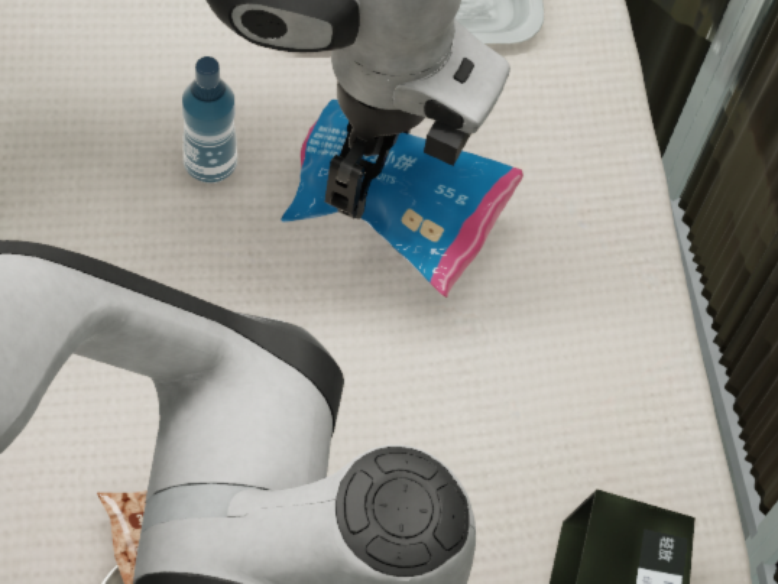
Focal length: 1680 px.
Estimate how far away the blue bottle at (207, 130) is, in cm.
138.9
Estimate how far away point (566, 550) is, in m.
1.345
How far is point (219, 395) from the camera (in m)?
0.904
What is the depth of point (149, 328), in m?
0.855
